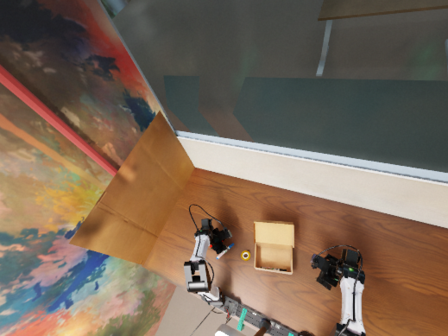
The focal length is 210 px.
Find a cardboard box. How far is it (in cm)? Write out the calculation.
Position in the image: (281, 237)
Opposite edges: (255, 247), (294, 247)
Span in the image = 294 - 255 = 39 px
True span: about 22.4 cm
Depth = focal length * true span / span in the image = 210 * 22.4 / 39 = 120.6 cm
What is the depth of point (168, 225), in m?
1.541
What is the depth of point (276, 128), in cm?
104.7
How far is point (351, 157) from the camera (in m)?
1.011
